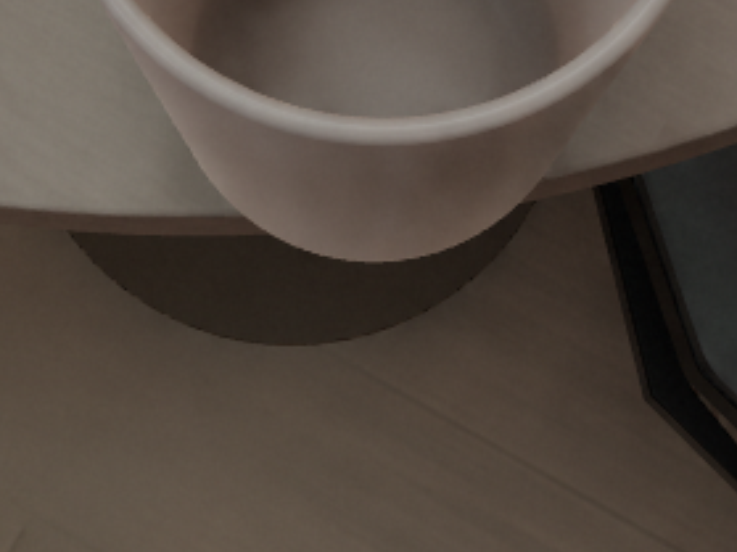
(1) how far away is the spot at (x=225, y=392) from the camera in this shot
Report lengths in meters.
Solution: roughly 1.008 m
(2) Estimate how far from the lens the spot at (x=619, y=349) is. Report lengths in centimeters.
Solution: roughly 101.7 cm
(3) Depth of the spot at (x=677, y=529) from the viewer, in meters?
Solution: roughly 0.995 m
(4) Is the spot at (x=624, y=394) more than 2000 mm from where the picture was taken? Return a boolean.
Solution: false
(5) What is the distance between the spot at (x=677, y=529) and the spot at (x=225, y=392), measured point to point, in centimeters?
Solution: roughly 32.9 cm
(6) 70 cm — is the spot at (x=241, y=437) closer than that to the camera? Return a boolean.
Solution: false
